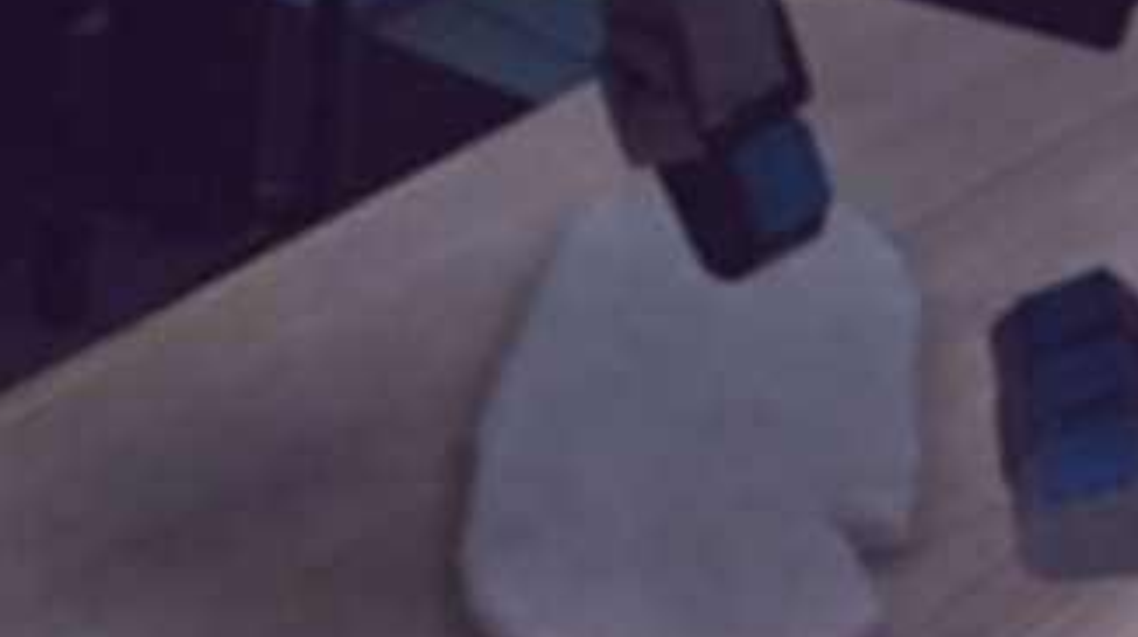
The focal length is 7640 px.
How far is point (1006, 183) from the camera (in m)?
1.60
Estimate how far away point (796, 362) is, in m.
1.51
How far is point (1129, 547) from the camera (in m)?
1.34
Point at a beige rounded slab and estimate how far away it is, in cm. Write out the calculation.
Location: (751, 411)
Edge pixels: (476, 429), (924, 472)
Span in the image = sqrt((924 - 476)**2 + (472 - 429)**2) = 450 px
Physical span ~ 8.8 cm
Distance = focal length * physical span / span in the image = 7640 * 8.8 / 450 = 149.4 cm
